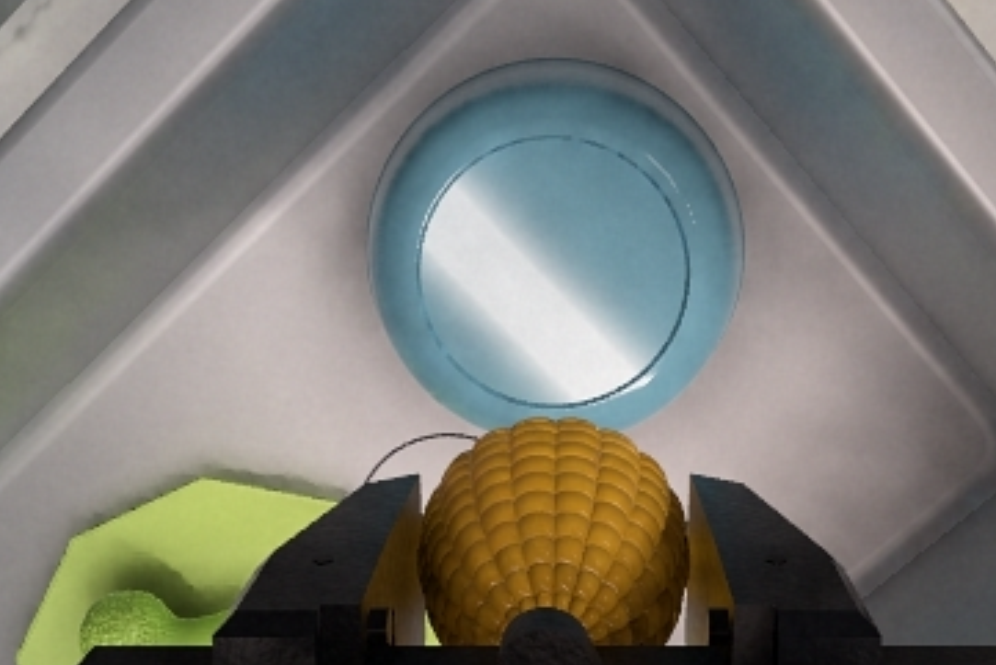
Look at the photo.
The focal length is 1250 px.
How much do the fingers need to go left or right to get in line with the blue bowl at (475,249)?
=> left: 15 millimetres
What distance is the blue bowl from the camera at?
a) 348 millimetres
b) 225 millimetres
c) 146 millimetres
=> b)
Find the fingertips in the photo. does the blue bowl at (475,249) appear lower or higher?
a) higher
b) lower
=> a)
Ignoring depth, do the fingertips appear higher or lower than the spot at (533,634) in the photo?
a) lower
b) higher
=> b)
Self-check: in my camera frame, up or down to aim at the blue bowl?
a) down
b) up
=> b)
